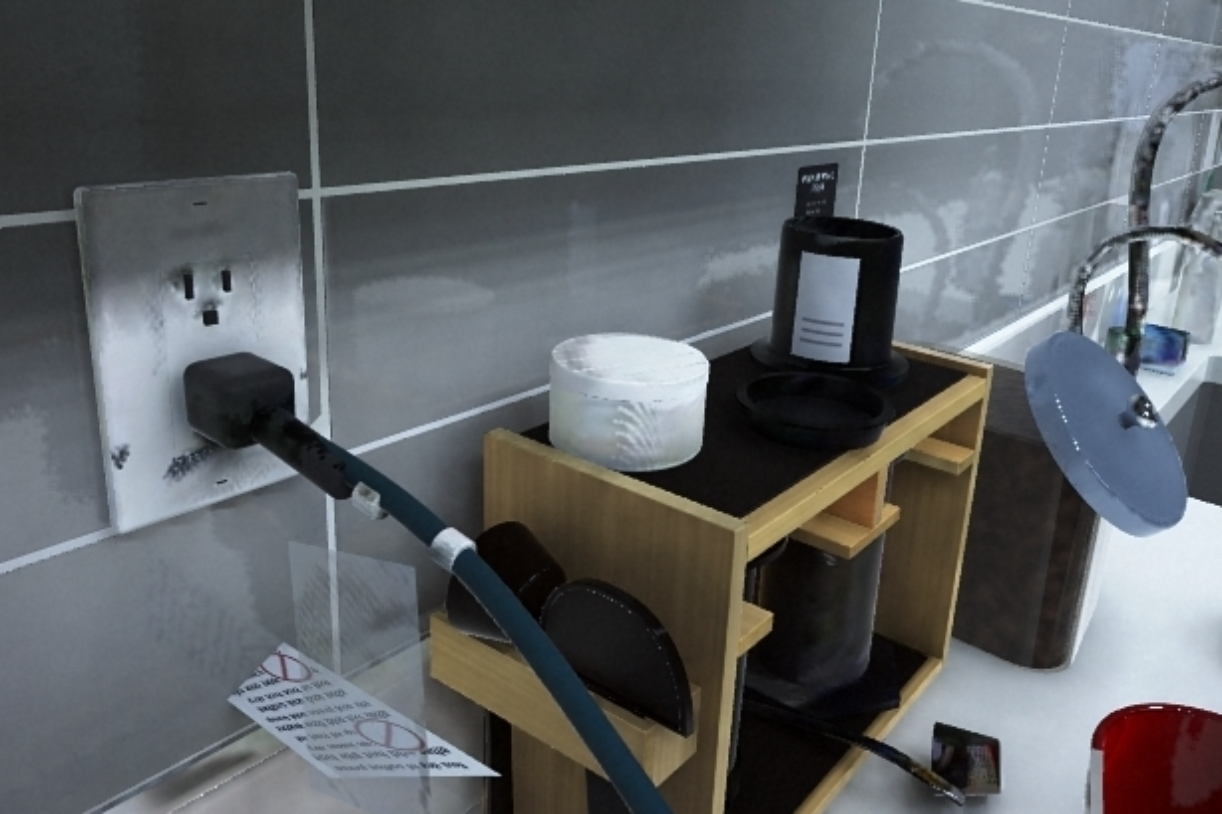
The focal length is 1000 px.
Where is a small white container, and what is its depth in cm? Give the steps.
Location: (631, 387)
Edges: (549, 402), (704, 402)
Size in the image = 704 - 549 = 155 px
Physical size ≈ 6.3 cm
Depth = focal length × physical size / size in the image = 1000 × 6.3 / 155 = 40.6 cm
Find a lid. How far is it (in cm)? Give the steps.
Location: (1117, 418)
Edges: (1046, 338), (1166, 530)
Size in the image = √((1166 - 1046)² + (530 - 338)²) = 226 px
Physical size ≈ 13.2 cm
Depth = focal length × physical size / size in the image = 1000 × 13.2 / 226 = 58.4 cm
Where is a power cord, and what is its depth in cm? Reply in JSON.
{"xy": [215, 397], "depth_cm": 30.7}
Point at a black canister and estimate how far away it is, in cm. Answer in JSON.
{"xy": [809, 331], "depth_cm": 51.6}
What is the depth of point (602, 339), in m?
0.438
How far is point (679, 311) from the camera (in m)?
0.555
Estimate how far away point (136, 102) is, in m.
0.300
